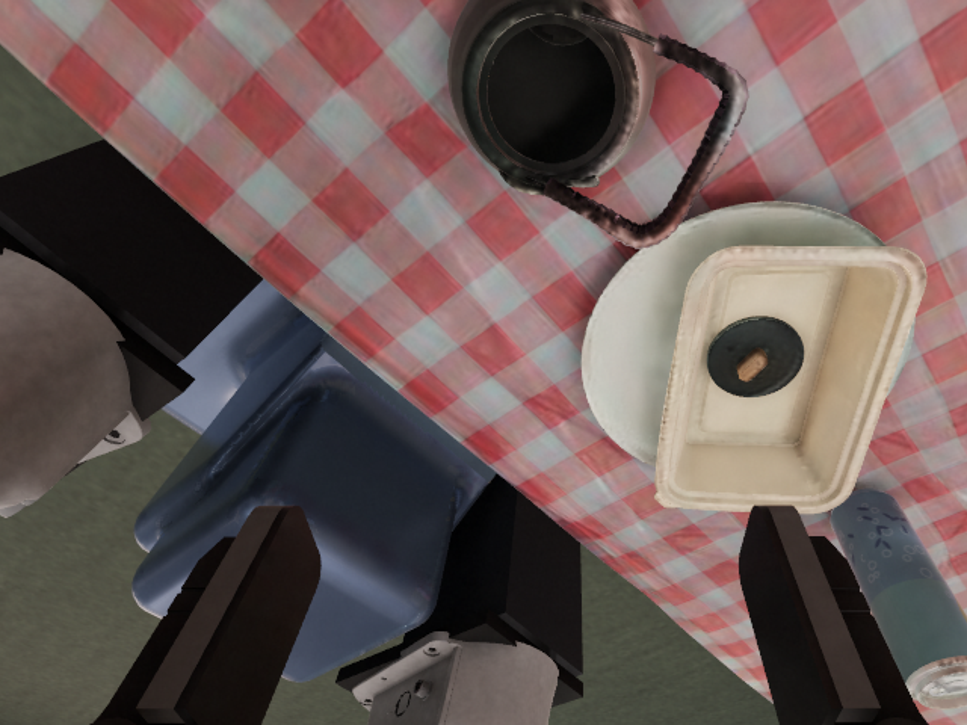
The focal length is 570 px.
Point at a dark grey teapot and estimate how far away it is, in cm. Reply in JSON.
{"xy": [531, 92], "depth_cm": 28.9}
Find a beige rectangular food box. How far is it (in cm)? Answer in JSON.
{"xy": [813, 286], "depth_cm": 33.7}
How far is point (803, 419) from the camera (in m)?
0.39
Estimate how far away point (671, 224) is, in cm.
25.2
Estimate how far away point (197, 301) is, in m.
0.42
